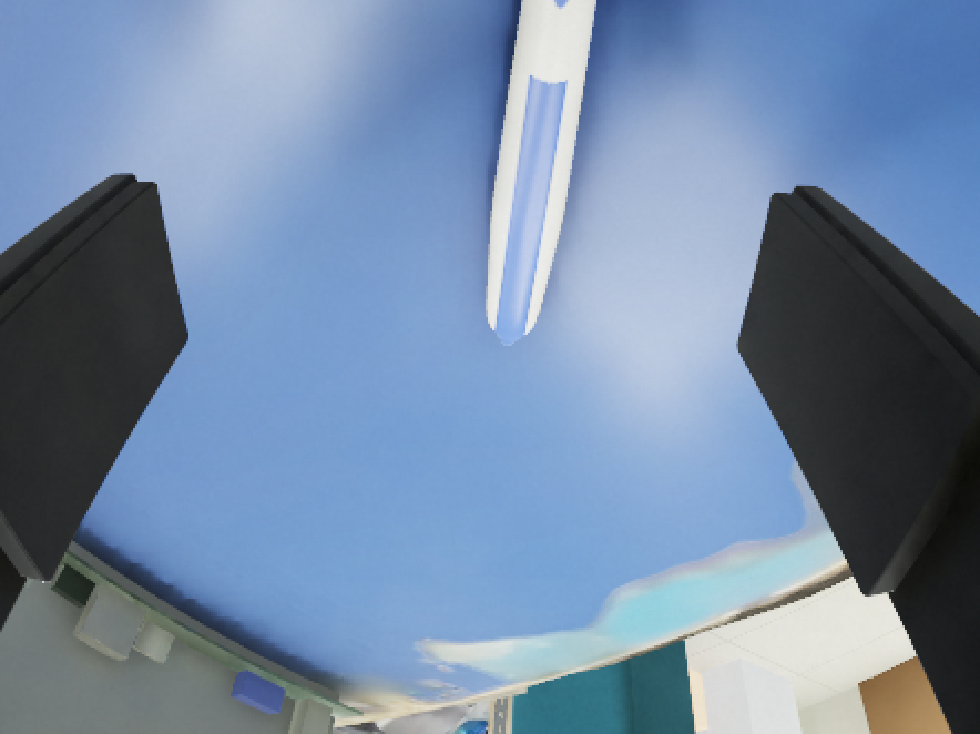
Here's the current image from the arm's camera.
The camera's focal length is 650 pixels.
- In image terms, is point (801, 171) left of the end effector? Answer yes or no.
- No.
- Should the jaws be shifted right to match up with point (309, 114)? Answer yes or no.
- No.
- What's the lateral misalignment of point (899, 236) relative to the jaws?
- Right 8.8 centimetres.
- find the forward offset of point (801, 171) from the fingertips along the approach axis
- 3.9 centimetres.
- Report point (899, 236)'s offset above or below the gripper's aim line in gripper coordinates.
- Down 1.4 centimetres.
